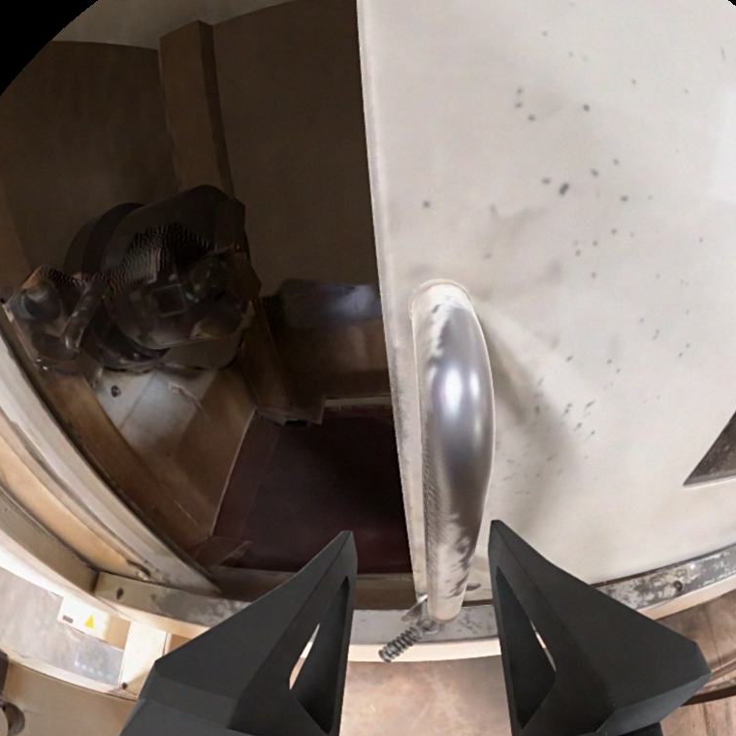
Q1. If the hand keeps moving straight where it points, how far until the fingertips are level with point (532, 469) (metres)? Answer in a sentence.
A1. The remaining forward travel before the fingers are even with point (532, 469) is 0.032 metres.

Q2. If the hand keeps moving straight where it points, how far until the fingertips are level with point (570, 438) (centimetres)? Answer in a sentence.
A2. In the pointing direction, the distance still to close between the jaws and point (570, 438) is 2.5 centimetres.

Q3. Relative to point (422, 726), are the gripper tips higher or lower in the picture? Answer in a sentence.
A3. The gripper tips are higher in the picture.

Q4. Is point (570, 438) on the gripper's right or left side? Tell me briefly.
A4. Measured against the claw, point (570, 438) lies right.

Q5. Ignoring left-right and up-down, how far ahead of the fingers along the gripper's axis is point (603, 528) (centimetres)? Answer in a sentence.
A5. Looking down the gripper's axis, the fingertips are behind point (603, 528) by 5.6 centimetres.

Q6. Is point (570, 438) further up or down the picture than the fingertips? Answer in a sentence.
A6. Point (570, 438) is further up in the picture.

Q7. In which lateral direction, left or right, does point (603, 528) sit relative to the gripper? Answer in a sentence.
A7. With respect to the fingers, point (603, 528) is located on the right.

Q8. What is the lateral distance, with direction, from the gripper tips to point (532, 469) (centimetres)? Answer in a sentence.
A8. The horizontal offset in the image from the tool tip to point (532, 469) is 4.4 centimetres to the right.

